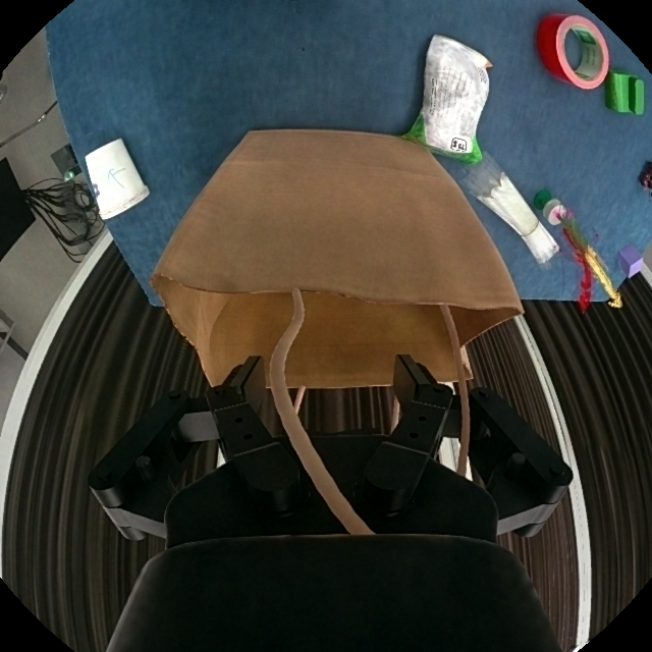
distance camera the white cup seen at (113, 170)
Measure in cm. 23.2 centimetres
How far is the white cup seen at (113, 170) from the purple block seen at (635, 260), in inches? 37.8 inches
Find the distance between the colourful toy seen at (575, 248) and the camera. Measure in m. 0.264 metres
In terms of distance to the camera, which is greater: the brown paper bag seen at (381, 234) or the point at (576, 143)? the point at (576, 143)
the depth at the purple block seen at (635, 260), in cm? 35.3 centimetres
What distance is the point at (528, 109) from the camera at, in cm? 22.4 centimetres
